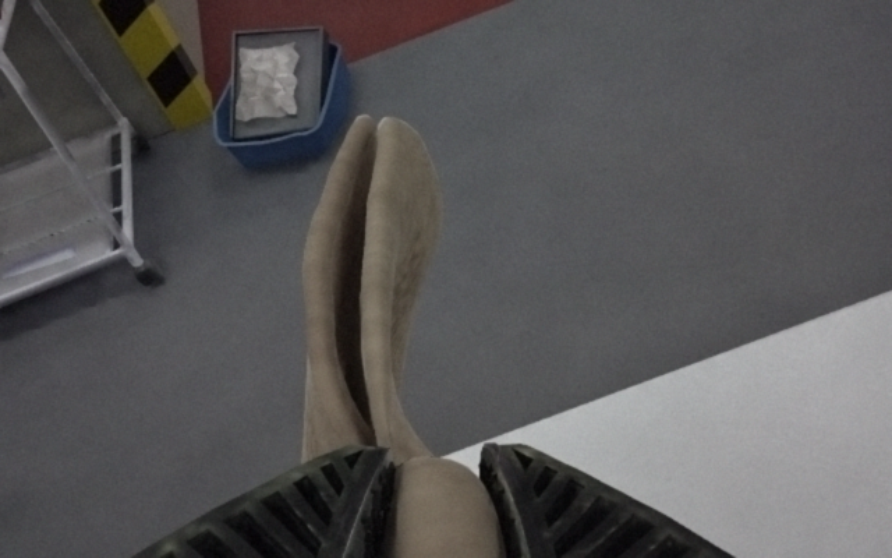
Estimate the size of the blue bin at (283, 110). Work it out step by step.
Physical size ≈ 27.7 cm
Edges: (282, 27), (282, 163)
Size in pixels = 163 − 27 = 136 px
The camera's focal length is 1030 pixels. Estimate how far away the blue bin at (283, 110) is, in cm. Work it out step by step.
Depth = focal length × physical size / size in pixels = 1030 × 27.7 / 136 = 209.8 cm
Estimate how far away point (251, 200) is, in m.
1.969
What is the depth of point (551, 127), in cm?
186.4
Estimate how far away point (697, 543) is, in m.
0.081
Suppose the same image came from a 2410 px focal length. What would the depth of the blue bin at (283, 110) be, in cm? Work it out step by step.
Depth = focal length × physical size / size in pixels = 2410 × 27.7 / 136 = 490.9 cm
